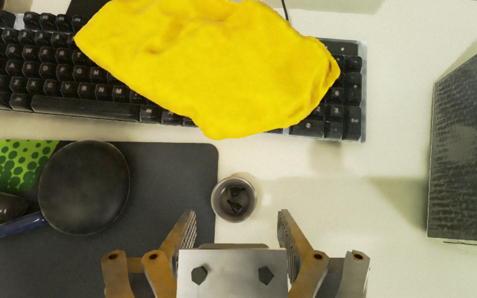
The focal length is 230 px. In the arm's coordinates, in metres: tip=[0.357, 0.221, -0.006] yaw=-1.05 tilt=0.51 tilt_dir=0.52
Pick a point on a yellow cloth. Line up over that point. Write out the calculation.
Yellow cloth: pixel (190, 52)
Where the gripper would land: (236, 220)
Gap right in the picture ≈ -0.045 m
Gap up in the picture ≈ 0.156 m
Picture right, in the arm's axes = (cos(yaw), sin(yaw)) = (cos(-1.05), sin(-1.05)) = (0.498, -0.867)
Picture up, in the arm's axes = (-sin(yaw), cos(yaw)) = (0.867, 0.498)
Move = gap right × picture right + gap up × picture up = -0.045 × (0.498, -0.867) + 0.156 × (0.867, 0.498) = (0.113, 0.117) m
Target = tip + move = (0.357, 0.221) + (0.113, 0.117) = (0.470, 0.338) m
Distance to move = √(0.113² + 0.117²) = 0.163 m
Lined up before the move (within 0.02 m)? 0.163 ≥ 0.02, so no
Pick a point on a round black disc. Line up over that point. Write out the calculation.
Round black disc: pixel (73, 179)
Where the gripper would land: (236, 220)
Gap right in the picture ≈ -0.149 m
Gap up in the picture ≈ 0.037 m
Picture right, in the arm's axes = (cos(yaw), sin(yaw)) = (cos(-1.05), sin(-1.05)) = (0.498, -0.867)
Picture up, in the arm's axes = (-sin(yaw), cos(yaw)) = (0.867, 0.498)
Move = gap right × picture right + gap up × picture up = -0.149 × (0.498, -0.867) + 0.037 × (0.867, 0.498) = (-0.042, 0.148) m
Target = tip + move = (0.357, 0.221) + (-0.042, 0.148) = (0.315, 0.369) m
Distance to move = √((-0.042)² + 0.148²) = 0.154 m
Lined up before the move (within 0.02 m)? 0.154 ≥ 0.02, so no
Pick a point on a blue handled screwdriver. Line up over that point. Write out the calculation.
Blue handled screwdriver: pixel (4, 231)
Where the gripper would land: (236, 220)
Gap right in the picture ≈ -0.214 m
Gap up in the picture ≈ -0.009 m
Picture right, in the arm's axes = (cos(yaw), sin(yaw)) = (cos(-1.05), sin(-1.05)) = (0.498, -0.867)
Picture up, in the arm's axes = (-sin(yaw), cos(yaw)) = (0.867, 0.498)
Move = gap right × picture right + gap up × picture up = -0.214 × (0.498, -0.867) + (-0.009) × (0.867, 0.498) = (-0.114, 0.181) m
Target = tip + move = (0.357, 0.221) + (-0.114, 0.181) = (0.243, 0.402) m
Distance to move = √((-0.114)² + 0.181²) = 0.214 m
Lined up before the move (within 0.02 m)? 0.214 ≥ 0.02, so no
